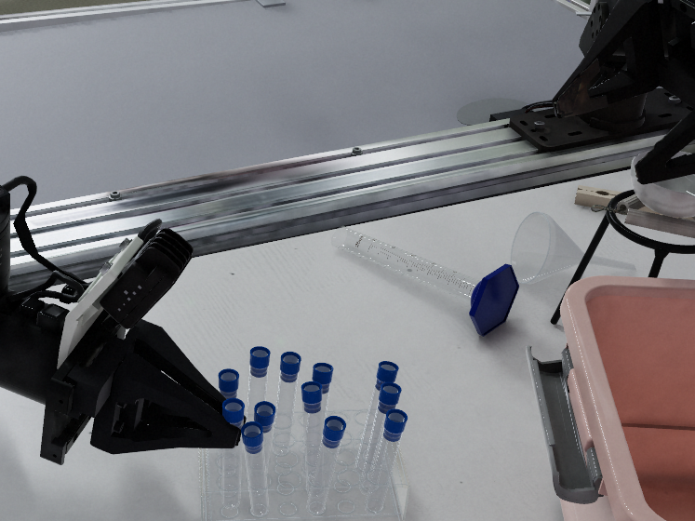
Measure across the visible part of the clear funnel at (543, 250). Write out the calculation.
Real span ≈ 5.7 cm
Endpoints: (528, 214), (554, 274)
Span in the image = √((554 - 528)² + (274 - 214)²) = 65 px
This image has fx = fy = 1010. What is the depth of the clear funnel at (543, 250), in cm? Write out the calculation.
Depth = focal length · real span / span in the image = 1010 · 5.7 / 65 = 88.6 cm
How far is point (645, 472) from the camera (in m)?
0.67
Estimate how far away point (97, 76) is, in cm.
117.0
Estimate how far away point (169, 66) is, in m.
1.20
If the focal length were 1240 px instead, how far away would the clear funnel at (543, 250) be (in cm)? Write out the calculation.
Depth = focal length · real span / span in the image = 1240 · 5.7 / 65 = 108.7 cm
